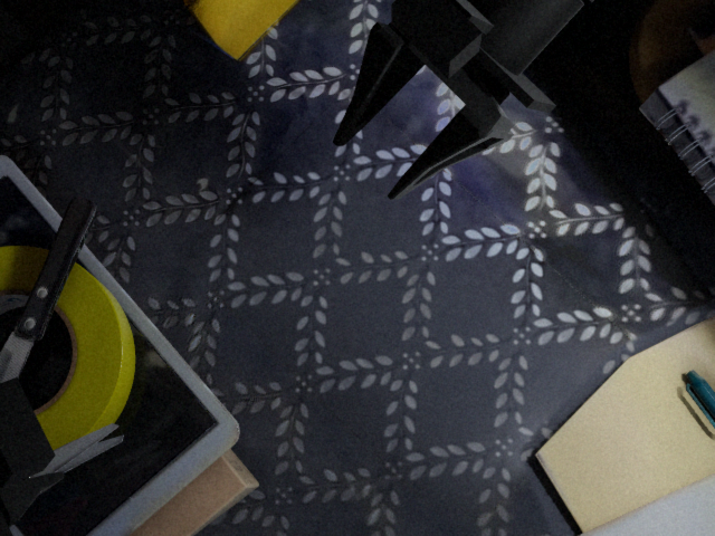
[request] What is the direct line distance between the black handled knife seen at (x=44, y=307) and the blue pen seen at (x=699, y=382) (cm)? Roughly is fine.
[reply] 42
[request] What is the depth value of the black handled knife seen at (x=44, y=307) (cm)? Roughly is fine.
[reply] 79
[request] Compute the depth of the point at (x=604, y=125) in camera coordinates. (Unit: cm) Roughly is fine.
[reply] 89
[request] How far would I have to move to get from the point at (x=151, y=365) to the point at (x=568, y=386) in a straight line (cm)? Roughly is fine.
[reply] 27
